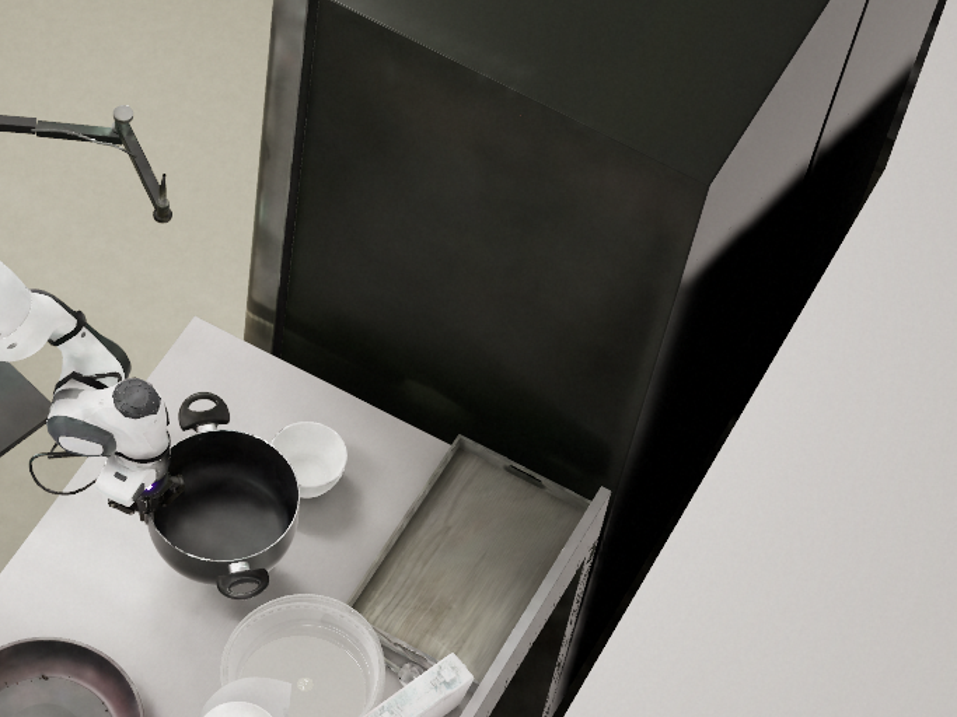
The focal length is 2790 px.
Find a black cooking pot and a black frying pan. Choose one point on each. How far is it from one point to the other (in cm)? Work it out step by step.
Black cooking pot: pixel (245, 495), depth ~ 452.4 cm
Black frying pan: pixel (72, 696), depth ~ 442.4 cm
Gap across the image ~ 41.6 cm
Depth gap = 452.4 - 442.4 = 10.0 cm
Straight-line distance = sqrt(gap across the image**2 + depth gap**2) = sqrt(41.6**2 + 10.0**2) = 42.8 cm
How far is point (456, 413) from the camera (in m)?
4.818
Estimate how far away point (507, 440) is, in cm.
479.8
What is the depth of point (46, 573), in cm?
455.2
